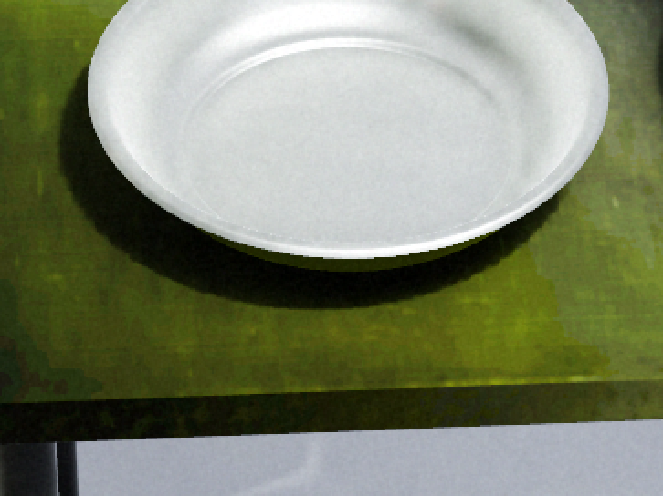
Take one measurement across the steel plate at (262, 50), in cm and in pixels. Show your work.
Actual size ≈ 16.6 cm
Edge pixels: (88, 97), (607, 97)
Apparent size = 607 - 88 = 519 px
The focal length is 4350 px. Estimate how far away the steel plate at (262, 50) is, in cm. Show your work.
Depth = focal length × actual size / apparent size = 4350 × 16.6 / 519 = 139.1 cm
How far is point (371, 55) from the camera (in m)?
1.449
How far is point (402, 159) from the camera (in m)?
1.408
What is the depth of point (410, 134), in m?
1.417
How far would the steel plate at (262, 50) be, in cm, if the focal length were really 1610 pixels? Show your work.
Depth = focal length × actual size / apparent size = 1610 × 16.6 / 519 = 51.5 cm
